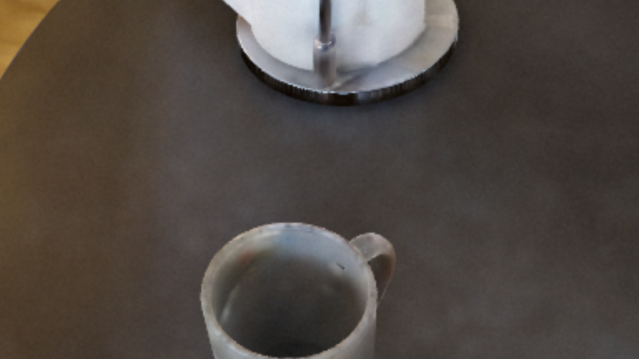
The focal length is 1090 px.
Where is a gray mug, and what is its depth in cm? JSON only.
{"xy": [315, 333], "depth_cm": 63.5}
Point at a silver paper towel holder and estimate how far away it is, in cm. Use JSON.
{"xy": [425, 68], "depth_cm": 78.4}
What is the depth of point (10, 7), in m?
2.16
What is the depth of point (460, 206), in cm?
71.2
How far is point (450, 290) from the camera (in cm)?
66.8
